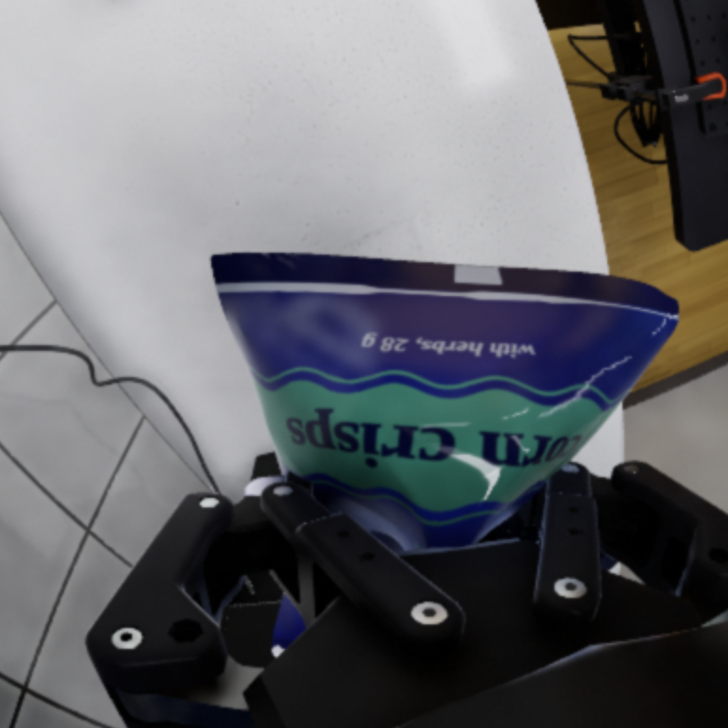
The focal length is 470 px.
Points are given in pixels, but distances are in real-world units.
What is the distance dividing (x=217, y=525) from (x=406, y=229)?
404 millimetres

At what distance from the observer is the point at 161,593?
0.074 meters

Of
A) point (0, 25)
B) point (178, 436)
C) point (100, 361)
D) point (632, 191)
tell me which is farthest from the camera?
point (632, 191)

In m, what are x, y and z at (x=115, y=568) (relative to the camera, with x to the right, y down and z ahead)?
(-0.284, 0.244, 0.460)

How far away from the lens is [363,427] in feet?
0.344

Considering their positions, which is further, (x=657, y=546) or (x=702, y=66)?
(x=702, y=66)

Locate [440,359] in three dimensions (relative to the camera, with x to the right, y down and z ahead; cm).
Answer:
(1.8, -0.1, 11.0)

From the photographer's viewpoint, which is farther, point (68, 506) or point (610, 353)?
point (68, 506)

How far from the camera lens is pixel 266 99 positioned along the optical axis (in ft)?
1.242

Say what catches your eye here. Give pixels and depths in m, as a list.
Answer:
- blue chip bag (485, 380): 0.105 m

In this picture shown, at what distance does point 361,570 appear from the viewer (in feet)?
0.259

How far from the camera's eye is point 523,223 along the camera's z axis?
45.2 centimetres

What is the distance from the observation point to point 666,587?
0.313 ft

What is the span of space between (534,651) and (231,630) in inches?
17.96

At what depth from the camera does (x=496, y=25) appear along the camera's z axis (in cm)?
33.6

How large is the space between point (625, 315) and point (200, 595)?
0.125 m

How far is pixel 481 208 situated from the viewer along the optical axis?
0.443 meters

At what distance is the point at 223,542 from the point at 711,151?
0.619 meters
